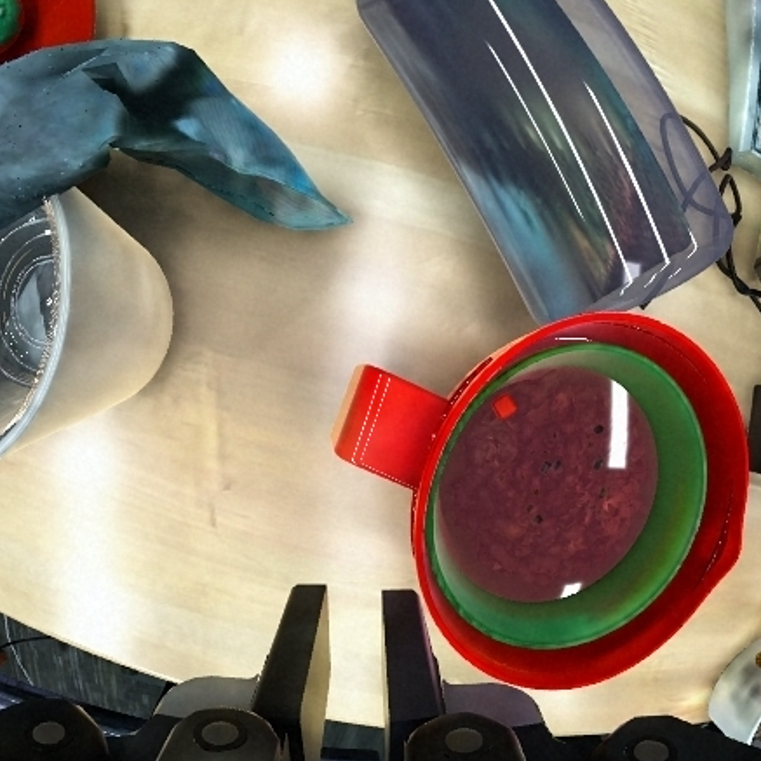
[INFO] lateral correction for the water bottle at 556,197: right
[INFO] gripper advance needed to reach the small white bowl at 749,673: 139 mm
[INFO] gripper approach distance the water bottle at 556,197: 73 mm
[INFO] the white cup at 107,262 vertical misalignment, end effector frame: up: 76 mm
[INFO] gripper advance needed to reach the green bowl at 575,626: 90 mm
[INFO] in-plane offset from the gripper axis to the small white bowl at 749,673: right: 252 mm, down: 165 mm
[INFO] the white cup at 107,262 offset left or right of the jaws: left: 73 mm
